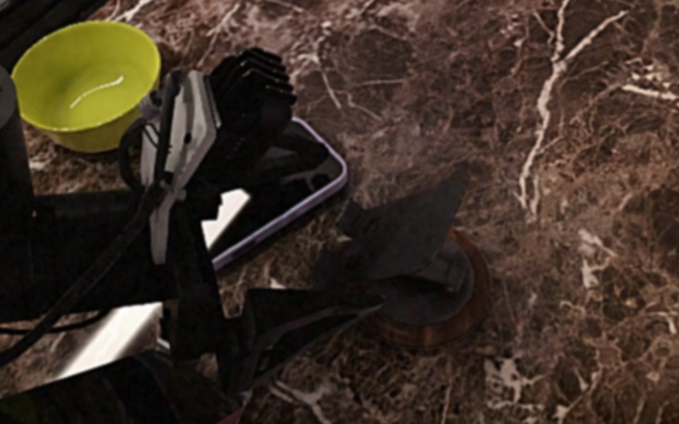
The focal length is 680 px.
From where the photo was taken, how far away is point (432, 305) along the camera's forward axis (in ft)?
1.403

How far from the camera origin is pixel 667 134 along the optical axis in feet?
1.684

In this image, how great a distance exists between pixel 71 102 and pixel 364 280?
30.1 cm

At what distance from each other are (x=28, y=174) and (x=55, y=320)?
0.064 m

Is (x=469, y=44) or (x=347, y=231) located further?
(x=469, y=44)

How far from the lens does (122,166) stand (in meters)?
0.298

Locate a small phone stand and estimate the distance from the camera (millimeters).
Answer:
[432,281], 425 millimeters

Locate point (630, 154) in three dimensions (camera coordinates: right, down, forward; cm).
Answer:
(21.1, -4.1, 50.4)

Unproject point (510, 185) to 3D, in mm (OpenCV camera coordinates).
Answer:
(122, -19, 492)

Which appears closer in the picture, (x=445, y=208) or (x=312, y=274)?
(x=445, y=208)

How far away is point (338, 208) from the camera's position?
48.5cm

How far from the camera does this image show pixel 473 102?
0.538 m

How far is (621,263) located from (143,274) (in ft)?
1.029

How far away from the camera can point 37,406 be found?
0.301 m

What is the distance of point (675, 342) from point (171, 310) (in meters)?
0.306

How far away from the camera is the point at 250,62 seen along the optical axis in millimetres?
251

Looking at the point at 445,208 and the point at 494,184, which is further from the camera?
the point at 494,184

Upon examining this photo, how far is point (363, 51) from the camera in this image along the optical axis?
575mm
